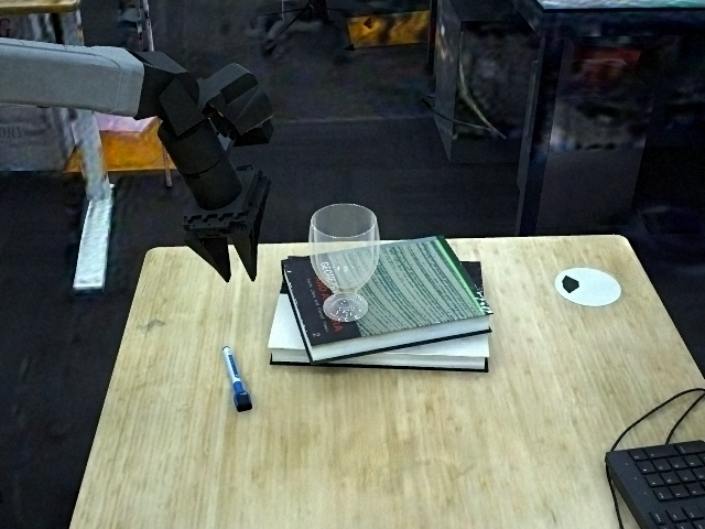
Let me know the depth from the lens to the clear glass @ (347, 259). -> In this image, the depth of the clear glass @ (347, 259) is roughly 102.2 cm.
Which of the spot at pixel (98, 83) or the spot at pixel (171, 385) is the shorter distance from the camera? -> In this photo, of the spot at pixel (98, 83) and the spot at pixel (171, 385), the one closer to the camera is the spot at pixel (98, 83).
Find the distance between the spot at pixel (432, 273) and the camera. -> The z-distance from the camera to the spot at pixel (432, 273) is 118.0 cm.
